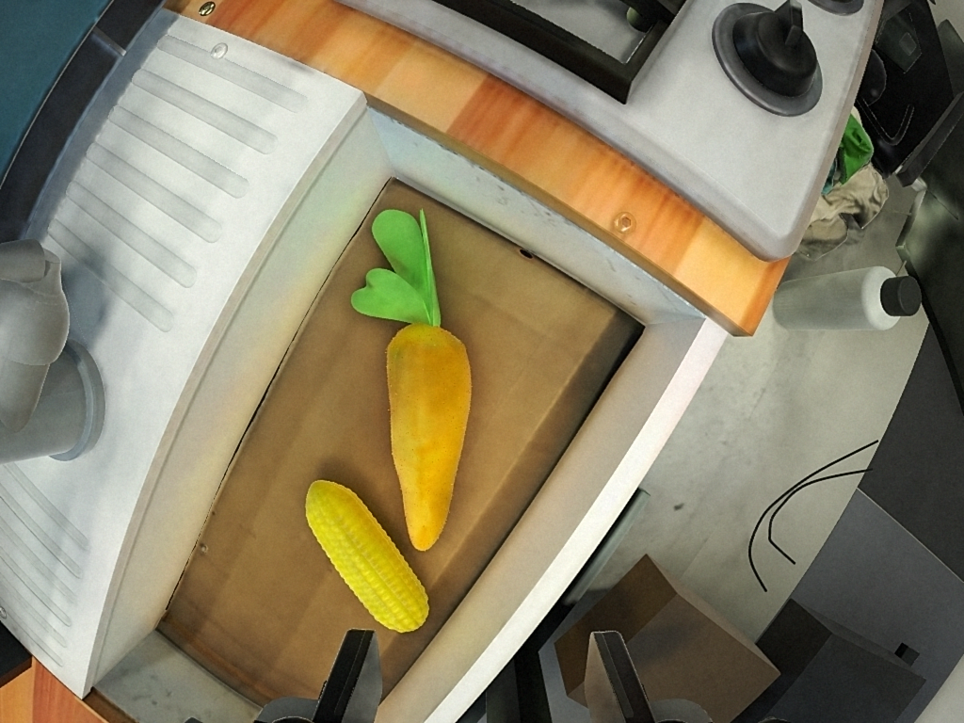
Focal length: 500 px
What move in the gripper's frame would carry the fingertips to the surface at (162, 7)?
left: 140 millimeters, up: 228 millimeters, forward: 49 millimeters
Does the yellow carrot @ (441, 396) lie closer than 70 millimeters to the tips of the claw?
no
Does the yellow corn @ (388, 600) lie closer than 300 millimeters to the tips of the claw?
yes
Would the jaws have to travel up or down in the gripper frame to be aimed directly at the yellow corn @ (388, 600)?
down
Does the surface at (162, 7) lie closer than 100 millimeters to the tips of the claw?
no
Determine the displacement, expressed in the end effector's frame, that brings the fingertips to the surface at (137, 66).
left: 146 millimeters, up: 198 millimeters, forward: 49 millimeters
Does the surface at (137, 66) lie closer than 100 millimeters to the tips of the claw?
no
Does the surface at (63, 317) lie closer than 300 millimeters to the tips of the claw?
yes
